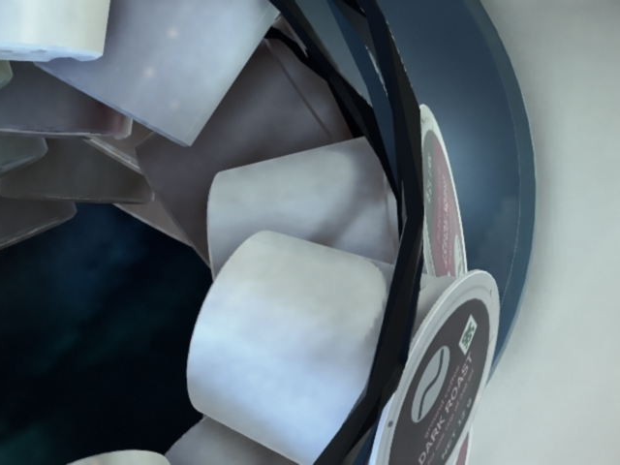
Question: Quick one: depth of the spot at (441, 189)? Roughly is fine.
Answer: 23 inches

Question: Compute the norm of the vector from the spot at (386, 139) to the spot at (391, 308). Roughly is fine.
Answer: 3 inches

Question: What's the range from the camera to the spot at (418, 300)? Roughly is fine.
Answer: 21 inches

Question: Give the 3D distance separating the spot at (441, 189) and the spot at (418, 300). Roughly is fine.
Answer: 2 inches

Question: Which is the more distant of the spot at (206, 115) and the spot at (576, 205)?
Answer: The spot at (576, 205)

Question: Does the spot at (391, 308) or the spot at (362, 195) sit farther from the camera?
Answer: The spot at (362, 195)

